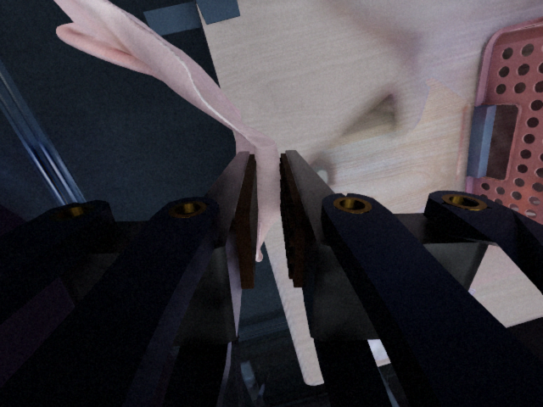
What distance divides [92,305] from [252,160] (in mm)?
70

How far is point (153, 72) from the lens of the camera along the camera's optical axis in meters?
0.095

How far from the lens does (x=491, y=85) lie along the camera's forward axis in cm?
23.7

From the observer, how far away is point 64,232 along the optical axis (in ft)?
0.107

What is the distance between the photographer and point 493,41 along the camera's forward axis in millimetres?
225

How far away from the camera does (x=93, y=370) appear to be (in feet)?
0.053

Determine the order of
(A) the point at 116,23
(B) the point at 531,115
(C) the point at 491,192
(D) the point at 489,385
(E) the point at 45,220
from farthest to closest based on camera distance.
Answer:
(C) the point at 491,192
(B) the point at 531,115
(A) the point at 116,23
(E) the point at 45,220
(D) the point at 489,385

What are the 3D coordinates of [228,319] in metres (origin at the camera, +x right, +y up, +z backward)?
(-0.008, -0.021, -0.043)

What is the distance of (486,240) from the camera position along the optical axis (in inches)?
1.21

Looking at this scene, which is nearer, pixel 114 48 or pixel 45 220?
pixel 45 220

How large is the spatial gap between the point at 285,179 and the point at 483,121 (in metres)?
0.287

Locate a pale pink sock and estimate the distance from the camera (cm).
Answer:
(140, 47), 8.1 cm

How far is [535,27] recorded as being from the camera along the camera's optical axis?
7.82 inches

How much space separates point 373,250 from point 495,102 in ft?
1.042

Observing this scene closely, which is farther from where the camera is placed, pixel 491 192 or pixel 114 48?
pixel 491 192

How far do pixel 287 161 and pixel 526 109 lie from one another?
0.895 feet

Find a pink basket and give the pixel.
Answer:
[513,36]

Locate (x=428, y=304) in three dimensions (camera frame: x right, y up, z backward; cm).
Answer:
(1.4, -0.9, -2.1)

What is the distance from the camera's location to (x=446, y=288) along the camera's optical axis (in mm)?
22
